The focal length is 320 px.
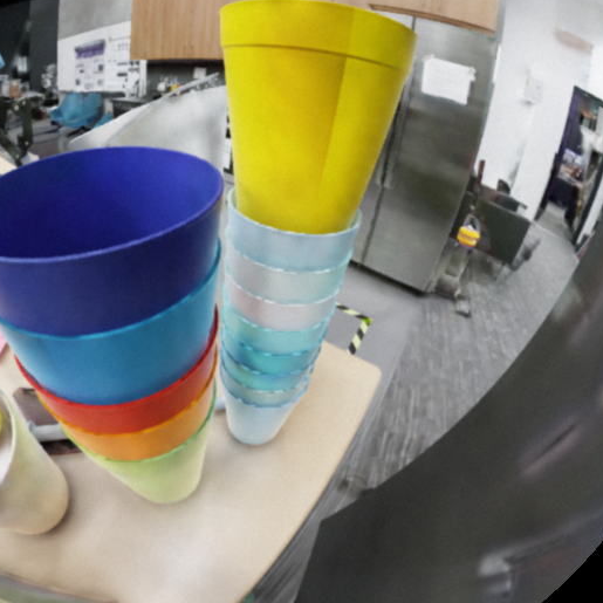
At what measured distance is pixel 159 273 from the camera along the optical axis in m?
0.068

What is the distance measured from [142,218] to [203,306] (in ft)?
0.219

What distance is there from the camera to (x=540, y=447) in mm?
275

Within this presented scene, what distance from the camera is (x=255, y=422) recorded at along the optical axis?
0.238 m

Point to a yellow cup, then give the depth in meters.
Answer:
[301, 82], 0.087 meters

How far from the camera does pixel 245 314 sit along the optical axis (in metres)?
0.168

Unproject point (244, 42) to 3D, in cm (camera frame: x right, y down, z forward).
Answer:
(-1.6, -8.8, 8.2)

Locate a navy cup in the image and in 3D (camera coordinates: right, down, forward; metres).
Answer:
(120, 225), at (-0.083, -0.034, 0.128)

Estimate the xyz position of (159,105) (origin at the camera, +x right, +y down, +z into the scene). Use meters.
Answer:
(-0.092, -0.130, 0.170)

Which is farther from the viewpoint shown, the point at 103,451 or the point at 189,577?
the point at 189,577

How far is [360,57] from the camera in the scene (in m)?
0.081

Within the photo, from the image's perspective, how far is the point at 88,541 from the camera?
0.169 meters

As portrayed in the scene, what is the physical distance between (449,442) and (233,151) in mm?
563

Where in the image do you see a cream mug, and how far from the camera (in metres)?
(28,471), 0.127 metres

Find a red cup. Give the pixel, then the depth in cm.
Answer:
[173,405], 10.5 cm

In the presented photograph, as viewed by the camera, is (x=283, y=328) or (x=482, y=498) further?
(x=482, y=498)

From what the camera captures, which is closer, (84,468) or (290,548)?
(84,468)

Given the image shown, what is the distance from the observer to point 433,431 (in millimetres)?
1477

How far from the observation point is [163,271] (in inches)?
2.69

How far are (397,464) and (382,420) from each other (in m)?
0.240

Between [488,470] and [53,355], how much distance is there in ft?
1.595
